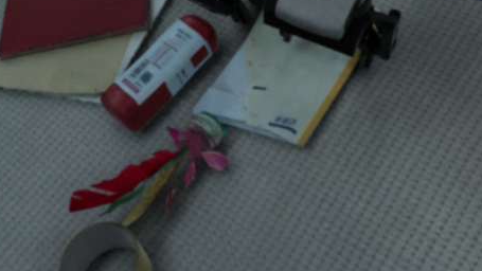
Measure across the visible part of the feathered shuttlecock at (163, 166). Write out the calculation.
Actual span ≈ 16.5 cm
Edge pixels: (90, 208), (225, 131)
Span in the image = √((225 − 90)² + (208 − 131)²) = 155 px
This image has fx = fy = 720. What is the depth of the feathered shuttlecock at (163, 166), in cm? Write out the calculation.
Depth = focal length × actual span / span in the image = 720 × 16.5 / 155 = 76.6 cm
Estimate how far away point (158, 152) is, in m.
0.775
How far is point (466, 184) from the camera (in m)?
0.710
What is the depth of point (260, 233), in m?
0.737
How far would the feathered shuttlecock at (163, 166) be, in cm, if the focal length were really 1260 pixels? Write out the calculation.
Depth = focal length × actual span / span in the image = 1260 × 16.5 / 155 = 134.1 cm
